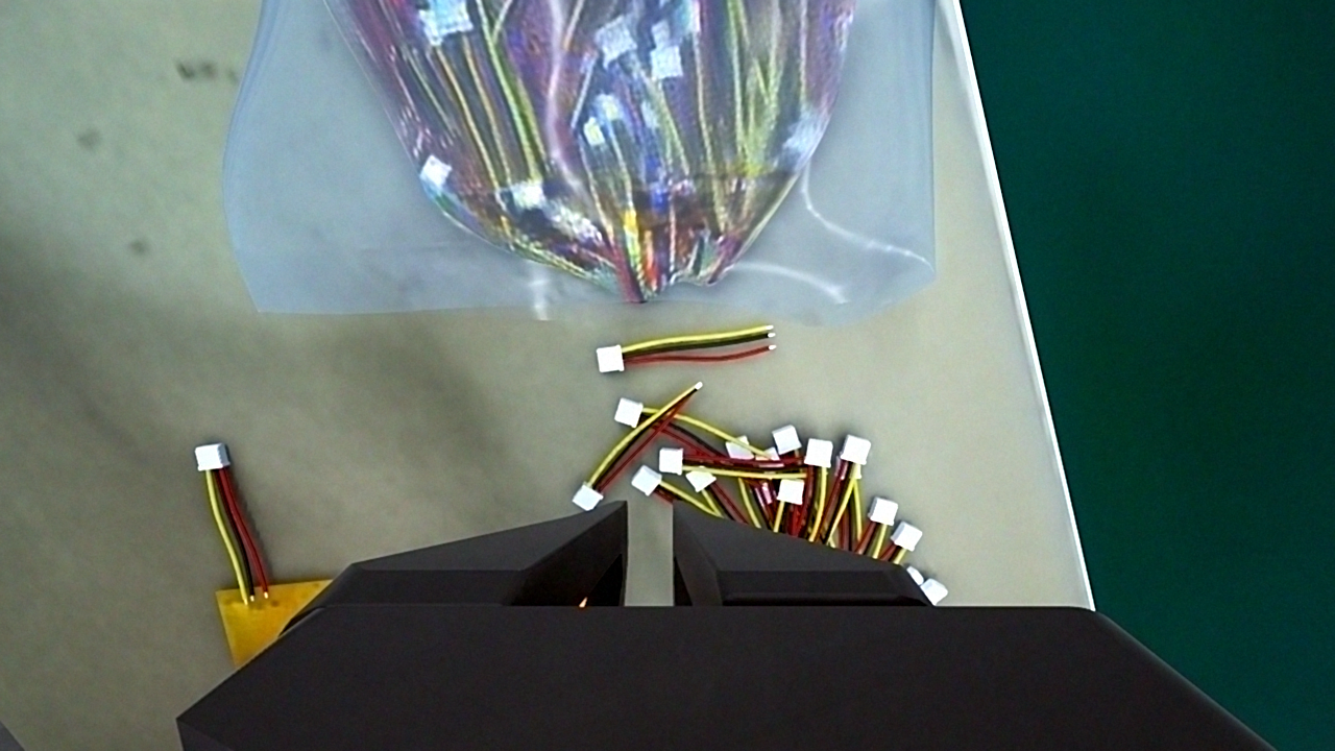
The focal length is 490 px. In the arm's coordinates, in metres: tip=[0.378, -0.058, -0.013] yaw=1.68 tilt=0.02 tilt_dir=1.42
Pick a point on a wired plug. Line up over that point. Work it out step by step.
Wired plug: pixel (886, 508)
Where the gripper would land: (651, 482)
Offset right in the image ≈ 0.070 m
Offset up in the image ≈ -0.009 m
Image right, in the arm's axes = (cos(yaw), sin(yaw)) = (cos(1.68), sin(1.68)) = (-0.109, 0.994)
Image up, in the arm's axes = (-sin(yaw), cos(yaw)) = (-0.994, -0.109)
Move = offset right × image right + offset up × image up = 0.070 × (-0.109, 0.994) + (-0.009) × (-0.994, -0.109) = (0.001, 0.071) m
Goal = tip + move = (0.378, -0.058) + (0.001, 0.071) = (0.379, 0.013) m
Length of the move = √(0.001² + 0.071²) = 0.071 m
Lined up already (within 0.02 m)? 0.071 ≥ 0.02, so no
